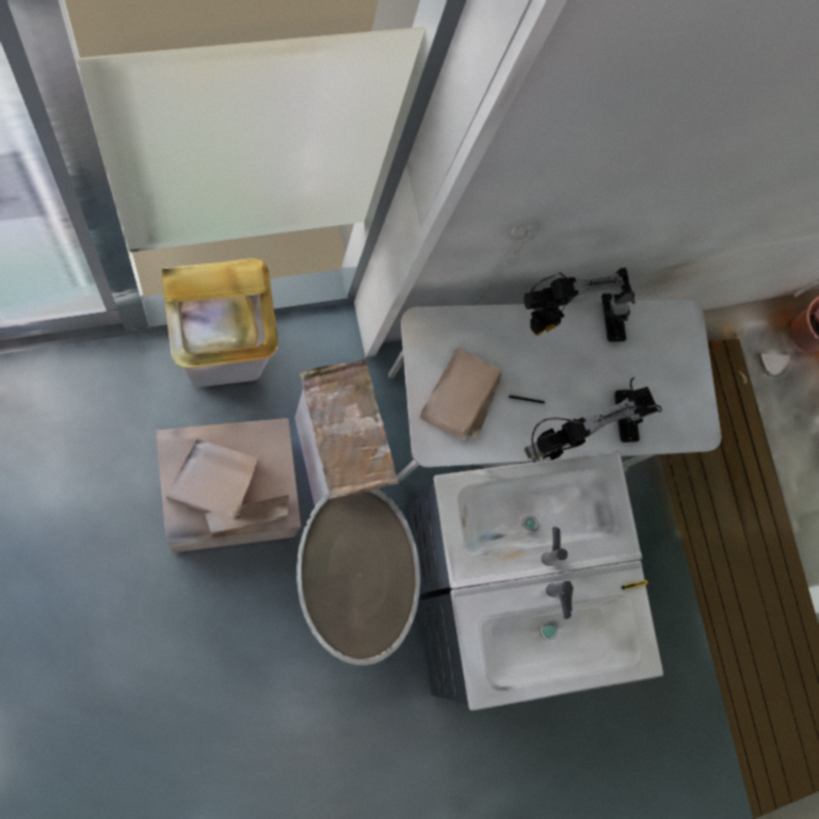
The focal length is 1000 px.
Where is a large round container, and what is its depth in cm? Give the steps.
Position in the image: (373, 559)
Endpoints: (297, 584), (419, 572)
Size in pixels = sqrt((419 - 297)**2 + (584 - 572)**2) = 123 px
True size ~ 45.6 cm
Distance from the camera = focal length * true size / size in pixels = 1000 * 45.6 / 123 = 370.7 cm
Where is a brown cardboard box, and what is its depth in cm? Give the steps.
Position in the image: (468, 406)
Endpoints: (445, 431), (481, 359)
Size in pixels = sqrt((481 - 445)**2 + (431 - 359)**2) = 80 px
True size ~ 29.9 cm
Distance from the camera = focal length * true size / size in pixels = 1000 * 29.9 / 80 = 373.8 cm
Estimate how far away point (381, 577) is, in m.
3.73
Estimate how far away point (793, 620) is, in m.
4.72
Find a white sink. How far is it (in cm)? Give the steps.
Position in the image: (513, 540)
Endpoints: (441, 532), (630, 503)
Size in pixels = sqrt((630 - 441)**2 + (532 - 503)**2) = 191 px
True size ~ 71.3 cm
Distance from the camera = focal length * true size / size in pixels = 1000 * 71.3 / 191 = 373.3 cm
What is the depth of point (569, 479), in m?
3.73
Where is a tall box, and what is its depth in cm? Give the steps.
Position in the image: (354, 464)
Endpoints: (332, 364), (364, 492)
Size in pixels = sqrt((364 - 332)**2 + (492 - 364)**2) = 132 px
True size ~ 48.3 cm
Distance from the camera = focal length * true size / size in pixels = 1000 * 48.3 / 132 = 365.9 cm
